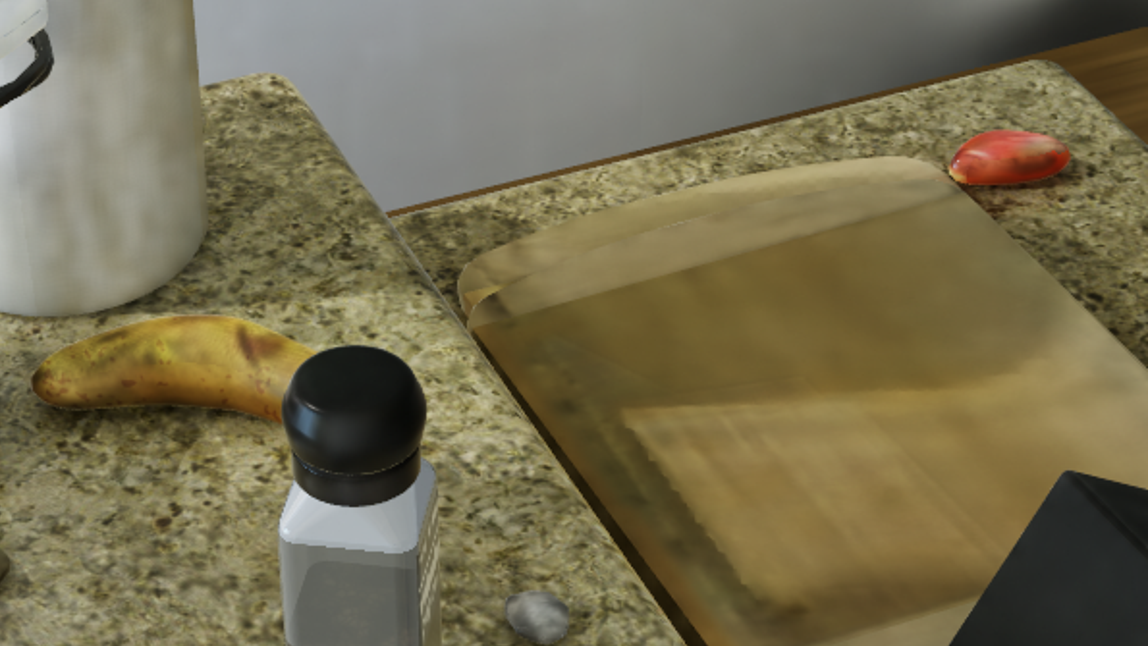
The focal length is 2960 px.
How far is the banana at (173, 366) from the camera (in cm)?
134.8
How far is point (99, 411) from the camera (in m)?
1.35
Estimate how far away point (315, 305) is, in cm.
140.3
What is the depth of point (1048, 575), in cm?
110.9
